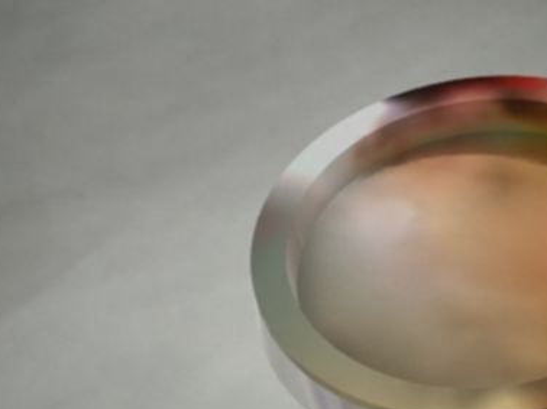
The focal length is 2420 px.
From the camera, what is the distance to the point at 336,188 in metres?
0.54

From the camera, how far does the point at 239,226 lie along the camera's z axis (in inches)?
28.33

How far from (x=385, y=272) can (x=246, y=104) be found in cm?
24.2

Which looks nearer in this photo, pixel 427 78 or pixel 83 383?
pixel 83 383

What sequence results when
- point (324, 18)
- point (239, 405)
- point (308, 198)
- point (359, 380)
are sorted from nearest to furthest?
point (359, 380) → point (308, 198) → point (239, 405) → point (324, 18)

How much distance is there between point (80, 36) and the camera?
0.79 metres

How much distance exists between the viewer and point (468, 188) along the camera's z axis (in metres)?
0.54

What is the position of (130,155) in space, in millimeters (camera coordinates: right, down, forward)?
(-44, -15, 749)

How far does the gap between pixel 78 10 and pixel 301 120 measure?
9.8 cm

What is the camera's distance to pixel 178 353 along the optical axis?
68.7cm

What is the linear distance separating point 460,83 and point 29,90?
0.26 m

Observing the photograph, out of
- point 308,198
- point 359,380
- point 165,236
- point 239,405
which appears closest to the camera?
point 359,380

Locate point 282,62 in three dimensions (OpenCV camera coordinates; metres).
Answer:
(0.003, -0.045, 0.768)

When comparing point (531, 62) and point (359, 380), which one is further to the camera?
point (531, 62)

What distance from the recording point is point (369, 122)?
542mm

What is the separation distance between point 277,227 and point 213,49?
26.1 centimetres

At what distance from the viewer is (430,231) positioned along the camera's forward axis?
0.53 m

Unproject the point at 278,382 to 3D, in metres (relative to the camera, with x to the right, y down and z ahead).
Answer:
(0.001, 0.050, 0.674)

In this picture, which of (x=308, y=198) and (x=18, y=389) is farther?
(x=18, y=389)

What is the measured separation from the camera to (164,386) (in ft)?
2.23

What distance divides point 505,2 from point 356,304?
0.28 metres

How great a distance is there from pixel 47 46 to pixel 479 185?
0.29 meters

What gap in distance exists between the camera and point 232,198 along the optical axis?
2.389 ft
